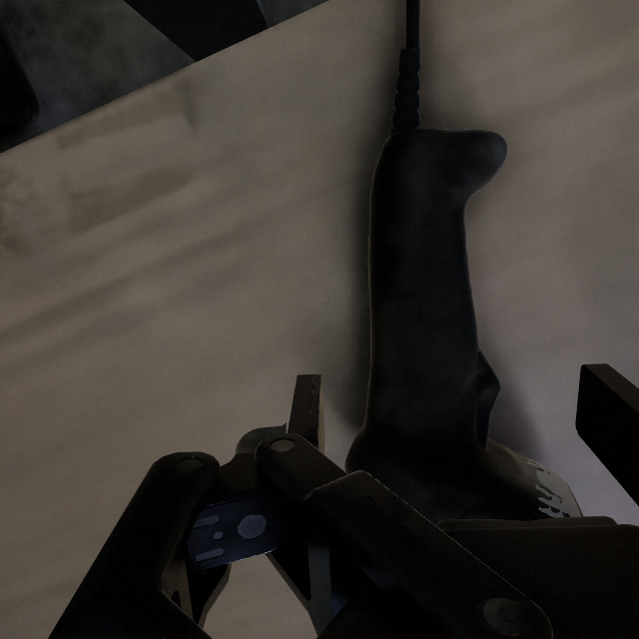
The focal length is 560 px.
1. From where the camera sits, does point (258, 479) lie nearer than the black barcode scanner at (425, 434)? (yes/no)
Yes
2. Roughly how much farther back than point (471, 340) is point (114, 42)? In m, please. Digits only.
0.700
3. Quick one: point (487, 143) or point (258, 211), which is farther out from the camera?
point (258, 211)
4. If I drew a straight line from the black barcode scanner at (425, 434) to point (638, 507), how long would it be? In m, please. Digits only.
0.129
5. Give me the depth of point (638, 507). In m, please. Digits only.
0.259
